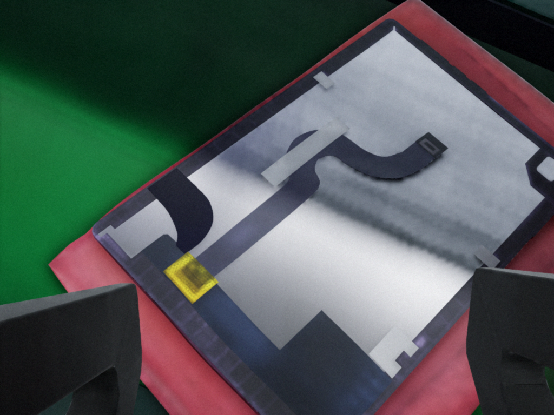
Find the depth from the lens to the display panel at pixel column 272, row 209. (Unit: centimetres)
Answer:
33.2 centimetres.
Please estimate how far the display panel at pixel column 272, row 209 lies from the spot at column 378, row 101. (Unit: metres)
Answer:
0.099 metres.
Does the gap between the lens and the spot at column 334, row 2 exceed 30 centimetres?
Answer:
Yes.
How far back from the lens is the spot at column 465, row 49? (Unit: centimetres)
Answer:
41.4 centimetres.
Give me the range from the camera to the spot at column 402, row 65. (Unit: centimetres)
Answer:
39.5 centimetres.
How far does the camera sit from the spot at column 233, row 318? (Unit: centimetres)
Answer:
30.1 centimetres.
